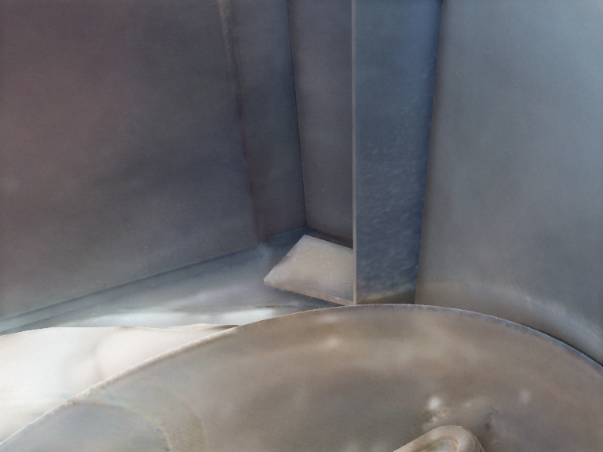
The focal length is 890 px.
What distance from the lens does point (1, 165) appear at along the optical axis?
21.9 cm

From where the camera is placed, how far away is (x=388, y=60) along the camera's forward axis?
17.4cm

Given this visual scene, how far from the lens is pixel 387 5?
16.5 cm

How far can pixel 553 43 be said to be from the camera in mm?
133

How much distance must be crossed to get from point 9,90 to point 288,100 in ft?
0.233

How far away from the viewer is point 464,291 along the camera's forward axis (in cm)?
19.4

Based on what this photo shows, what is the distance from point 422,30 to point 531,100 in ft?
0.118

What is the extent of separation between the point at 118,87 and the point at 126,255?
2.18 inches

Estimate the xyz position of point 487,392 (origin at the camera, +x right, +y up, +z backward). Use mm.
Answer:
(34, -30, -160)

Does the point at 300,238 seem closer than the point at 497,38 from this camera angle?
No

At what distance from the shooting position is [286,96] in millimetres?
235

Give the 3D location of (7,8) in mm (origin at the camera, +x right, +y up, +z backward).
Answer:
(-64, 48, -193)

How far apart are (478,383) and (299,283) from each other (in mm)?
94

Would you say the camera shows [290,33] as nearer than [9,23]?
No

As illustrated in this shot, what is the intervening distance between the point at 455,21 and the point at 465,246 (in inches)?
1.89

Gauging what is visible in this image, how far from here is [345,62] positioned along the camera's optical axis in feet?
0.723

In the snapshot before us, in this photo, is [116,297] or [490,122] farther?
[116,297]

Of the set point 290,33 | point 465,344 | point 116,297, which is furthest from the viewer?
point 116,297

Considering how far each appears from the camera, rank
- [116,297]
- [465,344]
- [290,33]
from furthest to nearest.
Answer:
[116,297] → [290,33] → [465,344]

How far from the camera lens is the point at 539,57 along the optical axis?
0.138 meters

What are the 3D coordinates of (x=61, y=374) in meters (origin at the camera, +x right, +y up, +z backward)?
(-0.058, -0.036, -0.214)

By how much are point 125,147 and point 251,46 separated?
0.041 m

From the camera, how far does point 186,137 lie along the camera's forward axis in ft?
0.756
